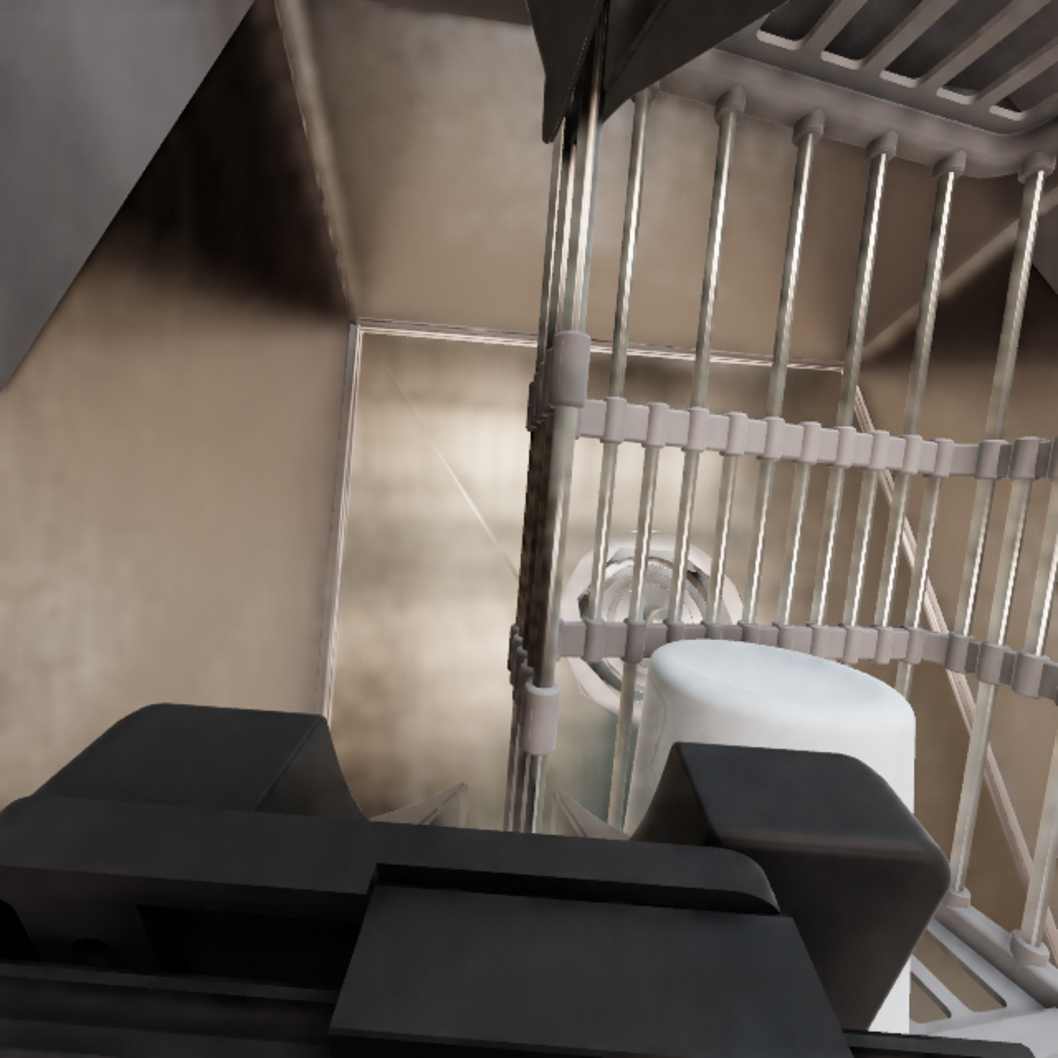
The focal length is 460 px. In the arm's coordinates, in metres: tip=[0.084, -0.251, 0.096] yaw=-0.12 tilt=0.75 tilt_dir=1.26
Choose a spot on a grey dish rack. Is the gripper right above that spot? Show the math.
Grey dish rack: pixel (805, 86)
Spot straight below the gripper: (486, 767)
Error right in the picture ≈ 0.081 m
Error up in the picture ≈ 0.248 m
Picture right, in the arm's axes = (cos(yaw), sin(yaw)) = (cos(-0.12), sin(-0.12)) = (0.993, -0.120)
Picture up, in the arm's axes = (-sin(yaw), cos(yaw)) = (0.120, 0.993)
Move = error right * picture right + error up * picture up = 0.081 * (0.993, -0.120) + 0.248 * (0.120, 0.993) = (0.110, 0.237) m
New position = tip + move = (0.084, -0.251) + (0.110, 0.237) = (0.194, -0.014) m
Length of the move = sqrt(0.110^2 + 0.237^2) = 0.261 m
Lined up (within 0.02 m)? 0.261 >= 0.02, so no
